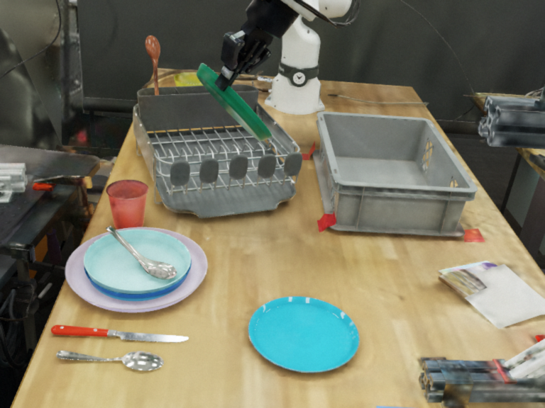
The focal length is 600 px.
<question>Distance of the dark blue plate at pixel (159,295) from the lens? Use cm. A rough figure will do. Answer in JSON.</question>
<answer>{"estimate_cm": 101}</answer>
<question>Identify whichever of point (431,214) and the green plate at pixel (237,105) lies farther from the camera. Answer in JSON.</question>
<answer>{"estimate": "point (431,214)"}</answer>
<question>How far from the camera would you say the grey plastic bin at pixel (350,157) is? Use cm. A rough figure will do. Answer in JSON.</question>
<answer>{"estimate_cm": 158}</answer>
